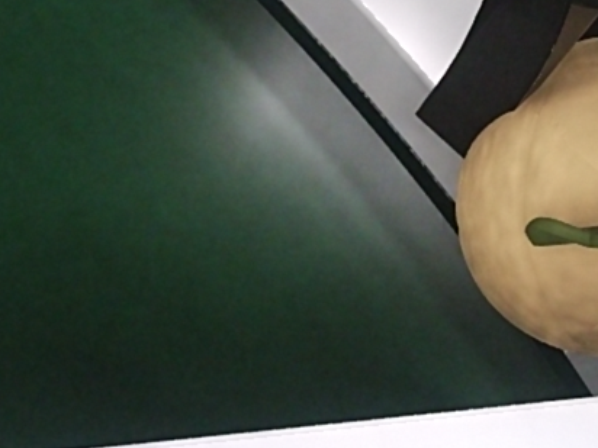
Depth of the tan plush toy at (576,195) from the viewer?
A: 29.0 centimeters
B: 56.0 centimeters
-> A
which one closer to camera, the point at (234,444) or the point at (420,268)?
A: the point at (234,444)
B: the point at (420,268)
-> A
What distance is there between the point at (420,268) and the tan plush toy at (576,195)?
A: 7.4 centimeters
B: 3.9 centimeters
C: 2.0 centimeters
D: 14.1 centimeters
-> D
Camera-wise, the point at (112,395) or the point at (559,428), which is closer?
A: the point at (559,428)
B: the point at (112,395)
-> A
